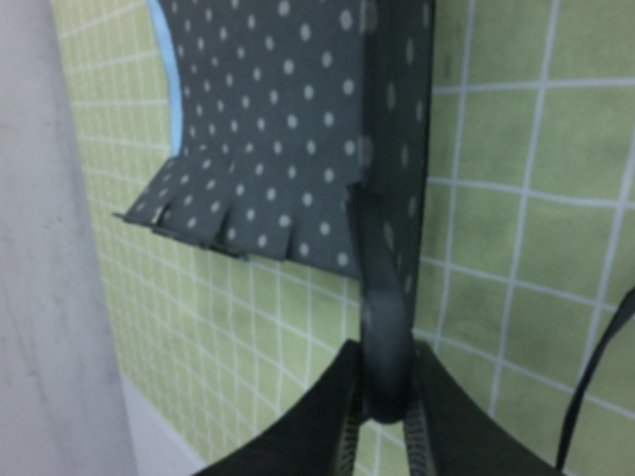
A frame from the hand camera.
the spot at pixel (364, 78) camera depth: 10 cm
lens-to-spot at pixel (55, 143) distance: 64 cm
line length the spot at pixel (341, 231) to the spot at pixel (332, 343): 10 cm
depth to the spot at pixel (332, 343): 29 cm
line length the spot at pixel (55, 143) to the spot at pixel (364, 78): 68 cm
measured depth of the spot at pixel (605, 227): 14 cm
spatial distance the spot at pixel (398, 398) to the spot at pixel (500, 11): 17 cm
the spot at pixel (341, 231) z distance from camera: 25 cm
